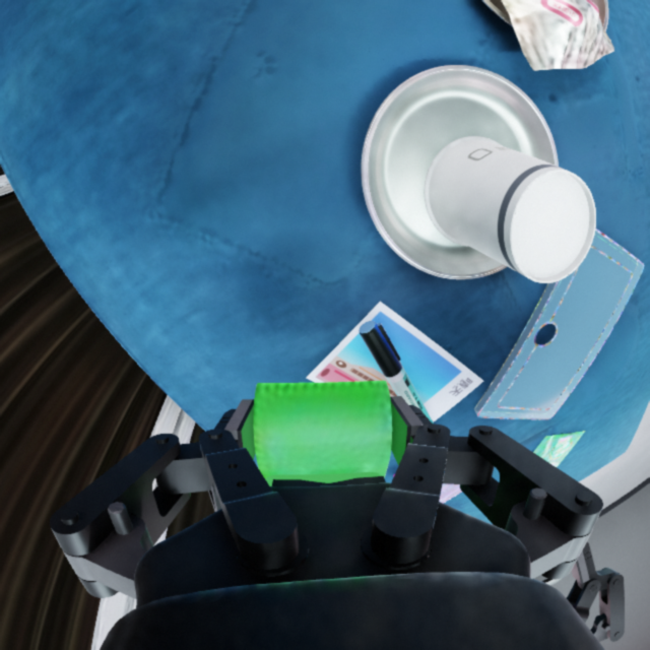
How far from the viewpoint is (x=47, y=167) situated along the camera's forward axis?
0.154 meters

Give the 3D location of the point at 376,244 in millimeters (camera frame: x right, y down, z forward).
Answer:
(33, -53, 204)

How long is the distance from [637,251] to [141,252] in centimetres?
43.4

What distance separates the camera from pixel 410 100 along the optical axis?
15.0cm

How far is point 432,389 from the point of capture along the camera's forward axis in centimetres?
27.4

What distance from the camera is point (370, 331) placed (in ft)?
0.718

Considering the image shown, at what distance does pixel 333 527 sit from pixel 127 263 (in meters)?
0.221

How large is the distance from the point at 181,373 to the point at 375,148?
0.748 ft

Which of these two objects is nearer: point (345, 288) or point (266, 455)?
point (266, 455)

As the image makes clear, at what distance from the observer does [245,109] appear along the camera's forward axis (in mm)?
155

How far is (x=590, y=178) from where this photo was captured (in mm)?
172

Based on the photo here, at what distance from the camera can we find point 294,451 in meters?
0.135

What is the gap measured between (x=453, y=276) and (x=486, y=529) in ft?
0.552

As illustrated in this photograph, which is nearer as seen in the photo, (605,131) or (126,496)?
(126,496)

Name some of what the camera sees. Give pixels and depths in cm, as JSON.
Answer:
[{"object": "green packet", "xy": [546, 450], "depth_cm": 35.2}, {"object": "plate", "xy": [455, 104], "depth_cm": 15.2}, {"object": "clear plastic lid", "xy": [530, 390], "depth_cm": 27.3}, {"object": "white cup", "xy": [542, 213], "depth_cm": 11.2}]

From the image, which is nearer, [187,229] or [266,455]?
[266,455]

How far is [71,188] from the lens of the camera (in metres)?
0.167

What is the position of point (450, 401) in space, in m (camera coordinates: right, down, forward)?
(0.119, 0.073, 0.284)
